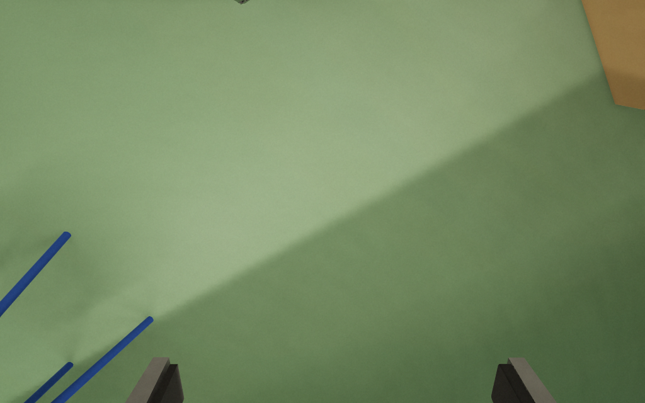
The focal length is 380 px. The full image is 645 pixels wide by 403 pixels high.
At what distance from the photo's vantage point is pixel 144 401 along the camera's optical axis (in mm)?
86

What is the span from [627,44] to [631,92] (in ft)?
0.40

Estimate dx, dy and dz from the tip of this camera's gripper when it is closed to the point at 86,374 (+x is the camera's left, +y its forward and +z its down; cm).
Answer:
(58.1, 83.0, 37.6)

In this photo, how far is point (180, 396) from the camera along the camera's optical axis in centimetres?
9.9

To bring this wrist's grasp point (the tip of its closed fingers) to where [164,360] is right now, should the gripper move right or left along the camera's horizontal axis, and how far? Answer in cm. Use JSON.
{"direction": "left", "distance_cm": 4.5}

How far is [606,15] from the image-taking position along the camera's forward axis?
31.05 inches

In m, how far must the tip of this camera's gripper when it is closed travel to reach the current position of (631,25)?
0.96

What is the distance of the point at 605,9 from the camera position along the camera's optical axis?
78.2 centimetres

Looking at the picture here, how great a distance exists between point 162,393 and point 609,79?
111.7cm

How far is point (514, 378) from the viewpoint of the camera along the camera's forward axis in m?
0.09

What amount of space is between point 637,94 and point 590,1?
8.84 inches

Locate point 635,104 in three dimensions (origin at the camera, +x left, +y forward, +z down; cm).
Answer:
(-70.1, 85.1, -21.6)

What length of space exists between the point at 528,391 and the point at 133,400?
91 mm

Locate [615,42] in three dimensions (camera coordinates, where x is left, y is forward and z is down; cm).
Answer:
(-62.1, 80.5, -33.7)

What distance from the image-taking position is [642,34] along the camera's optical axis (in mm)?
730

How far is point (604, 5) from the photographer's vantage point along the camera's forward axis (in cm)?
77.9

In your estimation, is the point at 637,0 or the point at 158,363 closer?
the point at 158,363

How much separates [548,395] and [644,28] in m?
0.92

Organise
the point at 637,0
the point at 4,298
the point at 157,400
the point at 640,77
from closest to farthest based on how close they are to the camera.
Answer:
the point at 157,400 < the point at 637,0 < the point at 640,77 < the point at 4,298

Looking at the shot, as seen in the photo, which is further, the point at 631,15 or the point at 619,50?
the point at 619,50

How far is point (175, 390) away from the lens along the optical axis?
0.10 m

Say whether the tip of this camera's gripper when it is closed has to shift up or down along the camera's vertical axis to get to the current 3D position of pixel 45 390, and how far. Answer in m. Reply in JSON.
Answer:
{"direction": "down", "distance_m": 0.495}

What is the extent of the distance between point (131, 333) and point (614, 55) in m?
1.39

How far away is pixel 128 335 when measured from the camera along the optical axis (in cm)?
106.5

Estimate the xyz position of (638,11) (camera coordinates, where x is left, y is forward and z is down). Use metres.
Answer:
(-0.588, 0.708, -0.355)

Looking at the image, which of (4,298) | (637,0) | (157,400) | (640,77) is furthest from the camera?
(4,298)

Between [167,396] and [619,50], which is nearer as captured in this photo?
[167,396]
